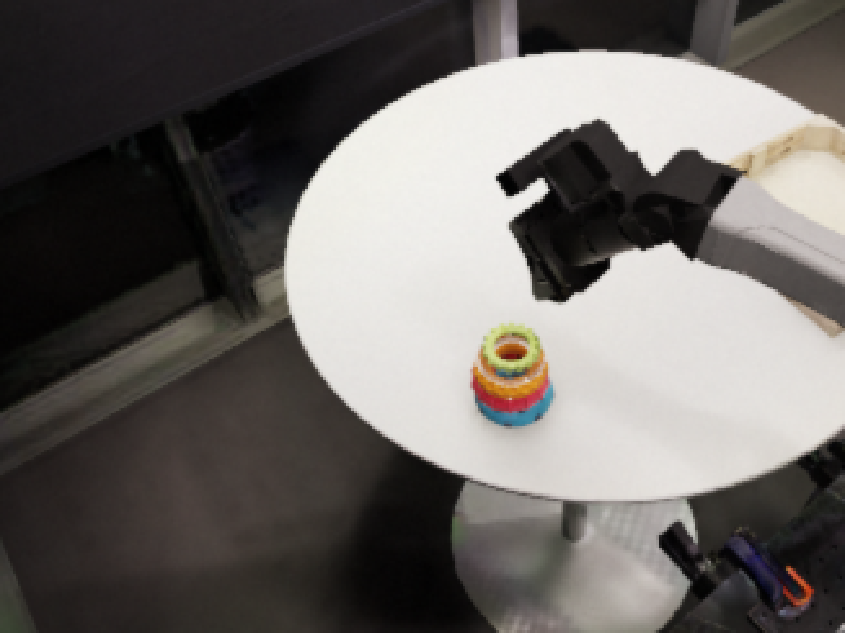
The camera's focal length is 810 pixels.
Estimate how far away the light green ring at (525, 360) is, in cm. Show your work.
Real span ≈ 6.4 cm
Edge pixels: (483, 348), (539, 348)
Span in the image = 539 − 483 = 56 px
Depth = focal length × real span / span in the image = 810 × 6.4 / 56 = 92.6 cm
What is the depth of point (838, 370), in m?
1.012
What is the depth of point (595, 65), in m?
1.488
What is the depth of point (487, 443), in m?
0.973
